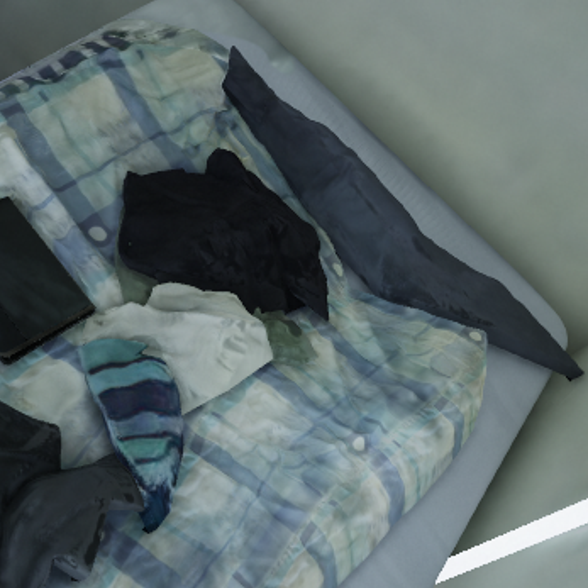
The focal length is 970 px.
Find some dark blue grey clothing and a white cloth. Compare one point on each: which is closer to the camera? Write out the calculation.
Dark blue grey clothing: at (378, 229), depth ~ 223.7 cm
White cloth: at (222, 351), depth ~ 184.4 cm
Comparison: 184.4 < 223.7
Answer: white cloth
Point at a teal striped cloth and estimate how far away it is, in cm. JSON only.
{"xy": [119, 392], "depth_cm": 174.4}
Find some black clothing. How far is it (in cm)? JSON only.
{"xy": [166, 221], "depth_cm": 194.6}
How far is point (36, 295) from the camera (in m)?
1.788
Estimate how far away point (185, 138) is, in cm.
217.0
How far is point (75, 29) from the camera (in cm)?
286.9
